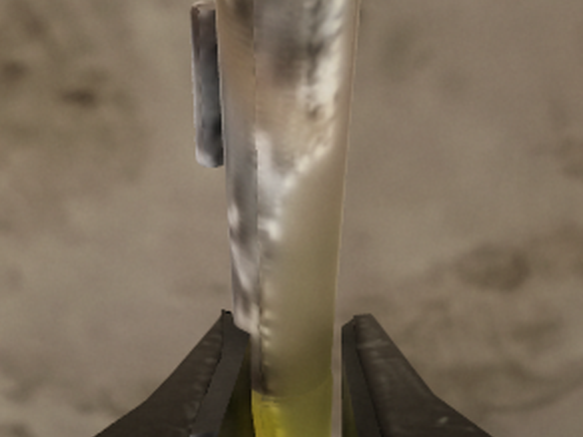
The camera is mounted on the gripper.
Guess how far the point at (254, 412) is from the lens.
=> 14.1 cm.
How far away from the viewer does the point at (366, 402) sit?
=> It's roughly 10.5 cm from the lens.
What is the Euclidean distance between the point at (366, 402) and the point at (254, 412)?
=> It comes to 3.9 cm.
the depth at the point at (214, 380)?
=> The camera is 11.4 cm from the point at (214, 380).
